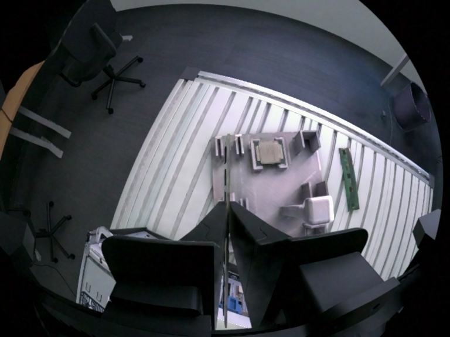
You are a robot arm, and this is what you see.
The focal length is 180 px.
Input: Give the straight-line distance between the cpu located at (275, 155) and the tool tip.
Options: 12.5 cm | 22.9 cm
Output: 22.9 cm
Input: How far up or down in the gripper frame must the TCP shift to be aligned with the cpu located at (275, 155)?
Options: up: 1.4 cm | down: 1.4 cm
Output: down: 1.4 cm
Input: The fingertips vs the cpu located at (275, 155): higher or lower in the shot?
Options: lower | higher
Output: lower
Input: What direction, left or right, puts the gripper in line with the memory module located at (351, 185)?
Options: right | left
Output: right
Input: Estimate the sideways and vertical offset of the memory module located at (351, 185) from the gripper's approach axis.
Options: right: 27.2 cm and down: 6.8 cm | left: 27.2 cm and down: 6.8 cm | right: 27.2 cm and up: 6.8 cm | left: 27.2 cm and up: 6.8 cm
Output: right: 27.2 cm and down: 6.8 cm
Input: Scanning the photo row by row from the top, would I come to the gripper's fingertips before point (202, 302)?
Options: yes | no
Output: yes
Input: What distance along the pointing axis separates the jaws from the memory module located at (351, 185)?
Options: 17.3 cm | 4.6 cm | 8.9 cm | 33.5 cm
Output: 17.3 cm
